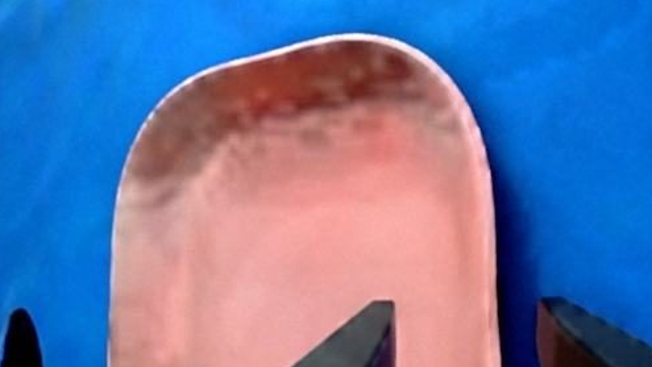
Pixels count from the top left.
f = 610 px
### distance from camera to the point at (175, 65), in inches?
That's 9.4 inches.

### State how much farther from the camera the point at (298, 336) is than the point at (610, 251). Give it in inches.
Around 2.1 inches deeper.

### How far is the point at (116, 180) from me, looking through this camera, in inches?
It's 10.0 inches away.

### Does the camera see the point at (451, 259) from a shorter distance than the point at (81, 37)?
yes

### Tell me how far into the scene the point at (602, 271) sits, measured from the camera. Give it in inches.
It's about 5.2 inches away.

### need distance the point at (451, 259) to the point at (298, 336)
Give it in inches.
2.2 inches or so.

